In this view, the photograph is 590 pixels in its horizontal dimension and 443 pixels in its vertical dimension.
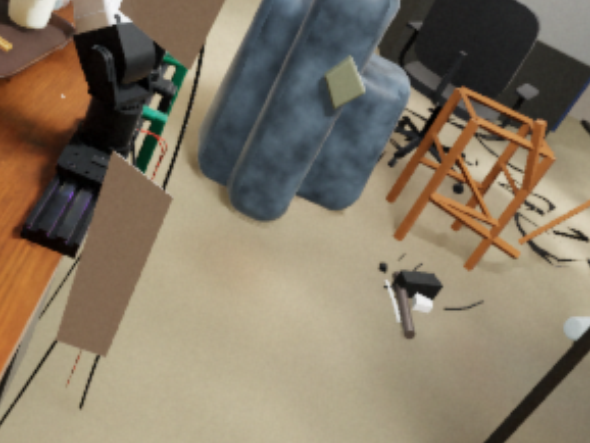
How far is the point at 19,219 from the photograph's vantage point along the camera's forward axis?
78.4cm

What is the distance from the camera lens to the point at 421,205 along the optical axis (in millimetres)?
2871

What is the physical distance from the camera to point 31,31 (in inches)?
45.33

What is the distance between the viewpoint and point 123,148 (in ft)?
3.00

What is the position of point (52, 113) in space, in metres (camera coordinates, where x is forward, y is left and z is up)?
(0.991, 0.324, 0.144)

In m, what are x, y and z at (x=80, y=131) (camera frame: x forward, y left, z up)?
(0.899, 0.259, 0.108)

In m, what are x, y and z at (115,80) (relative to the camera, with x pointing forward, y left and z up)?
(0.850, 0.204, 0.160)

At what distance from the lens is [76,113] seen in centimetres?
102.1

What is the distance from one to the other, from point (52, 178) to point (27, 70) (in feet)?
0.87

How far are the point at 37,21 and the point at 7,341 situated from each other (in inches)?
25.75

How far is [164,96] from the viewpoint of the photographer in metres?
1.14

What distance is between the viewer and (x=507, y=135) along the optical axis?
8.970ft

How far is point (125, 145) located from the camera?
915 millimetres

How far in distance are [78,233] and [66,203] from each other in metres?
0.05

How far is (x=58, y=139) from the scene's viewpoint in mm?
945
